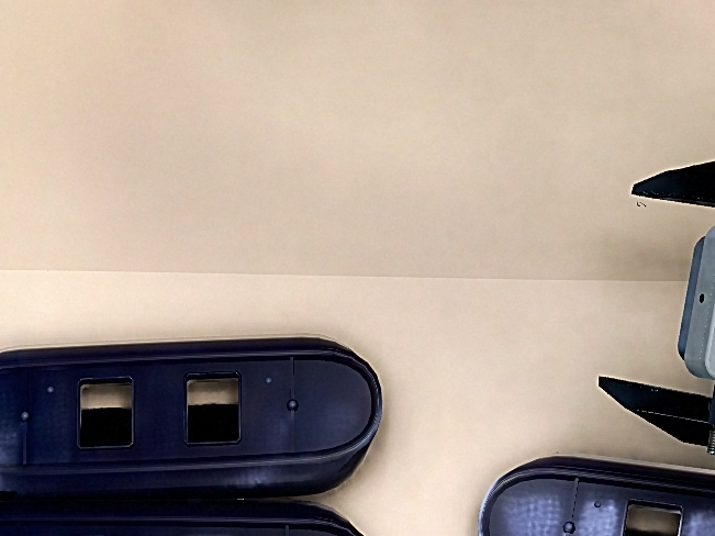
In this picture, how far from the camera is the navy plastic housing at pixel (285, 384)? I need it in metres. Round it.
about 1.5 metres

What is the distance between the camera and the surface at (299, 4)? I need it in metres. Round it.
about 1.6 metres

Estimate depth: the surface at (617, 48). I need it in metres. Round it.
about 1.6 metres

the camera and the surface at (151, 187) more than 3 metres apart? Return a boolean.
false

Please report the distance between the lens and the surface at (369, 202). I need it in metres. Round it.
about 1.6 metres

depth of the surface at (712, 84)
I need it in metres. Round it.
about 1.6 metres

